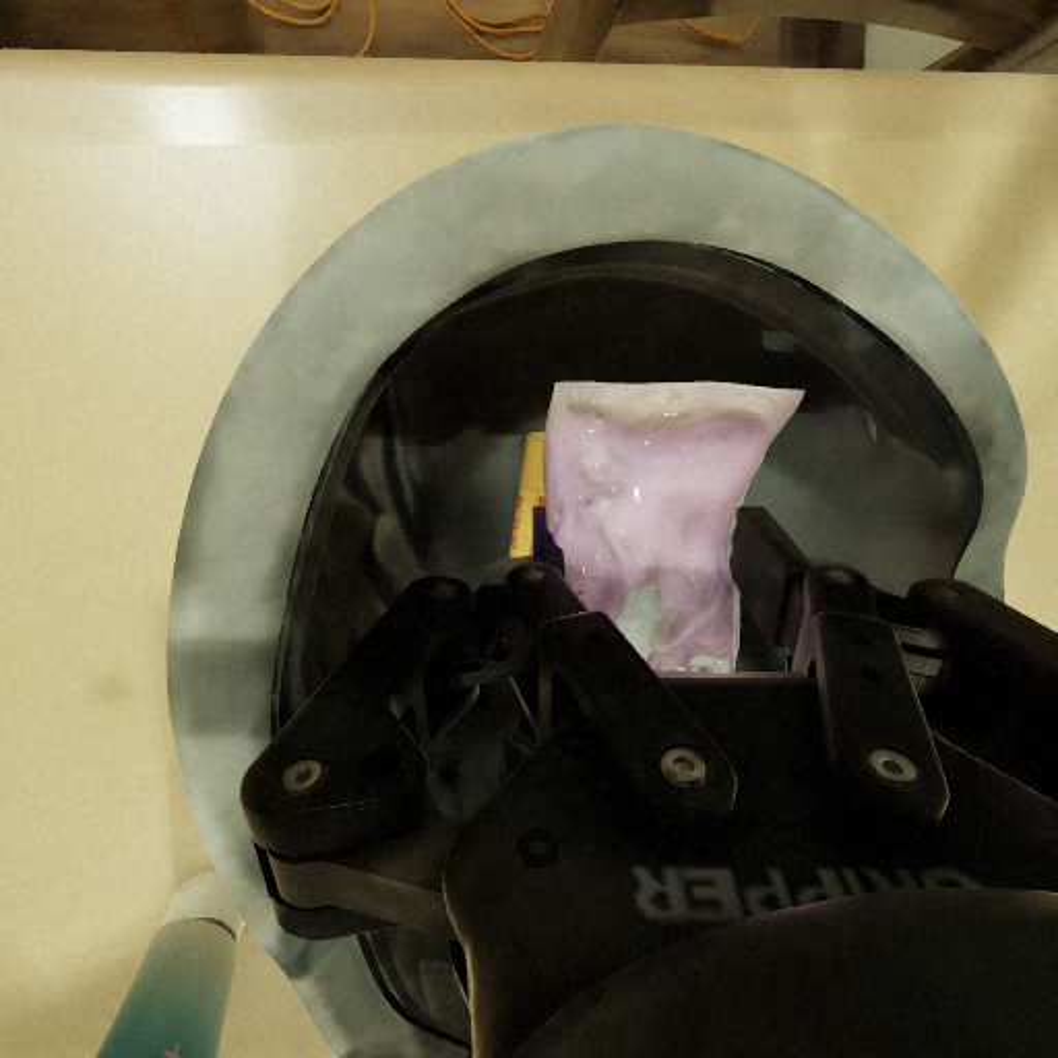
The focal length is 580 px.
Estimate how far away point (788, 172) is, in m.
0.111
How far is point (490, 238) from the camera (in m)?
0.100
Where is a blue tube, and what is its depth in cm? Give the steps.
Position in the image: (174, 1003)
Edge pixels: (128, 984), (229, 1005)
Apparent size = √((229 - 128)² + (1005 - 984)²) = 103 px
Physical size ≈ 3.4 cm
Depth = focal length × physical size / apparent size = 580 × 3.4 / 103 = 19.1 cm
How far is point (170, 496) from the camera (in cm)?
20.8
